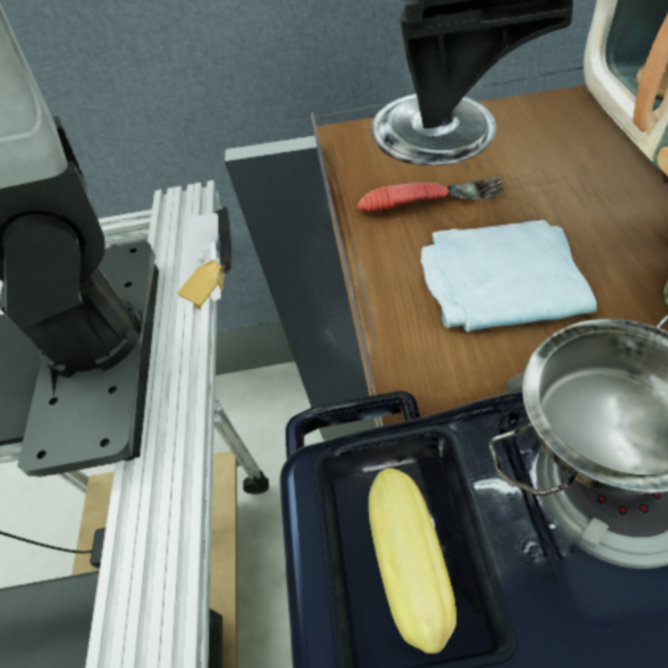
What's the range from the camera to the silver metal pot @ (622, 404) (inches)? Tell me briefly. Answer: It's about 10.7 in away.
How far from the red handled fork @ (373, 201) is the silver metal pot @ (622, 404) (inches)? Tell me briefly. Answer: Roughly 11.0 in.
I want to know how far the light blue cloth @ (490, 289) is from the camera. [inches] Tell me briefly. Answer: The camera is 15.5 in from the light blue cloth @ (490, 289).
Could you estimate how far the yellow food @ (423, 609) is from the camera (inches)? Tell me briefly. Answer: Its depth is about 9.0 in.
camera-to-spot at (388, 292) minus camera-to-spot at (576, 623) (inches)? Tell me briefly. Answer: It's 7.9 in farther away.
